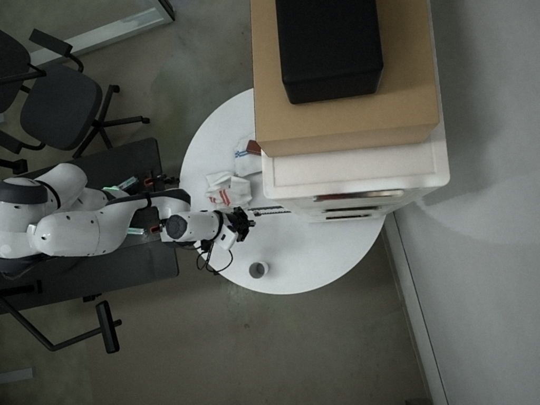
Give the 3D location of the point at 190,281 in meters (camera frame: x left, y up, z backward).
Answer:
(0.534, -0.530, -2.208)

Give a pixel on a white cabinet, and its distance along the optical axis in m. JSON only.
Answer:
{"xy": [343, 198], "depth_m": 0.544}

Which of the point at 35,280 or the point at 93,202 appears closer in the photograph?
the point at 93,202

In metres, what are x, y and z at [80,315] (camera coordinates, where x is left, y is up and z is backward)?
(1.346, -0.802, -2.338)

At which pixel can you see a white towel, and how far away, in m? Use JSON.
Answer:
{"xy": [219, 190], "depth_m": 1.389}

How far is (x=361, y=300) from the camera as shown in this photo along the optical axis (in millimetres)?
1992

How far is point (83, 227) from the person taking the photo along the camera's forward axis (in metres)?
0.749

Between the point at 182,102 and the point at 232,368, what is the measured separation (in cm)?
184.0

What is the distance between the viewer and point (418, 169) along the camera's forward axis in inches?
20.55

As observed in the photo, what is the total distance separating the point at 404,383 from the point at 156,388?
1.567 m

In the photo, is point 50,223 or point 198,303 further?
point 198,303

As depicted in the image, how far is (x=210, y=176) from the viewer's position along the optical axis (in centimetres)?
145.1

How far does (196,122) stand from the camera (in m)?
2.319

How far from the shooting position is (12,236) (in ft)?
2.335

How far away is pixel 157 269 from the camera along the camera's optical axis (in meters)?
1.372

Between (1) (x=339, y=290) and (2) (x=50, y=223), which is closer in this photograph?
(2) (x=50, y=223)

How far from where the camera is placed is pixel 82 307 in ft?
7.679

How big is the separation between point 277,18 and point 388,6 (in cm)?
16.9

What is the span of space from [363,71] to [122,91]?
2.497 metres

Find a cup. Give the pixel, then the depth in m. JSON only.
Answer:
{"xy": [257, 272], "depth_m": 1.365}
